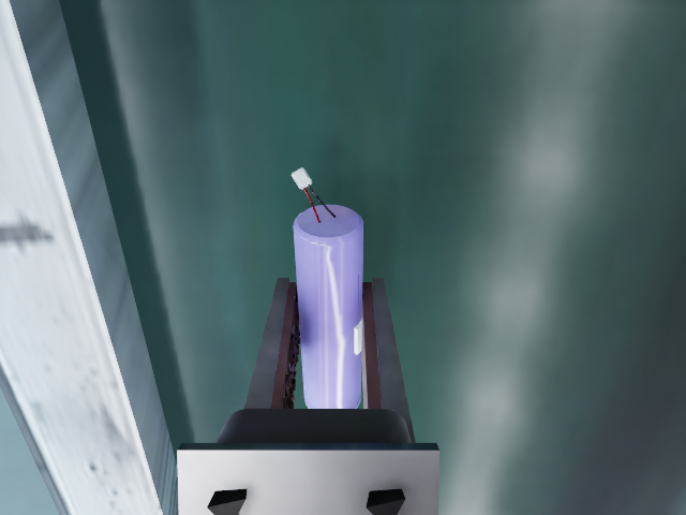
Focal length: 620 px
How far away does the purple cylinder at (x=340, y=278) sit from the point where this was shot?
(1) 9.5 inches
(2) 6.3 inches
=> (2) 6.3 inches
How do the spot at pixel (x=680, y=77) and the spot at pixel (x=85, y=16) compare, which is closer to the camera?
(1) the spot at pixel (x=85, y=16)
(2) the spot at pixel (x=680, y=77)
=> (1) the spot at pixel (x=85, y=16)
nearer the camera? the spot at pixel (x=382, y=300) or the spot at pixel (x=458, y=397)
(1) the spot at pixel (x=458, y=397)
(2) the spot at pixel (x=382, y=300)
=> (2) the spot at pixel (x=382, y=300)
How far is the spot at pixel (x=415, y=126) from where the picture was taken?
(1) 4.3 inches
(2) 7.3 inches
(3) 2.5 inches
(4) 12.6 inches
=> (2) 7.3 inches
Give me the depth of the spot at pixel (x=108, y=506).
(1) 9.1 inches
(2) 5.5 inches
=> (1) 9.1 inches
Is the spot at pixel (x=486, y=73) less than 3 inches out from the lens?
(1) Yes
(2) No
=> (2) No
